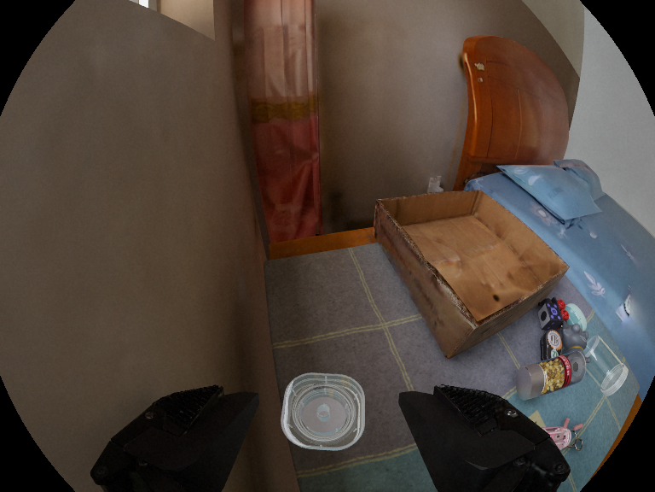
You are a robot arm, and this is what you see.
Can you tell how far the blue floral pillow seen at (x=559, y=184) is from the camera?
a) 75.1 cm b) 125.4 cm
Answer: a
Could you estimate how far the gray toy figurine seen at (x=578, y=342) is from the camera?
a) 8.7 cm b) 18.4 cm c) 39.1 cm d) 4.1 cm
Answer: b
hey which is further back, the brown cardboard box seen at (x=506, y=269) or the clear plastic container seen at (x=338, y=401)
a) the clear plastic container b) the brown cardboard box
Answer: b
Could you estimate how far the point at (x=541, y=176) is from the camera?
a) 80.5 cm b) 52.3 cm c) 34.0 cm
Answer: a
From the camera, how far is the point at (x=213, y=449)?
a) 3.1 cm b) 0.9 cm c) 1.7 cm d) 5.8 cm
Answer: d
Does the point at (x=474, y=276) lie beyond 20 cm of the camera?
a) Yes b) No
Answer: a
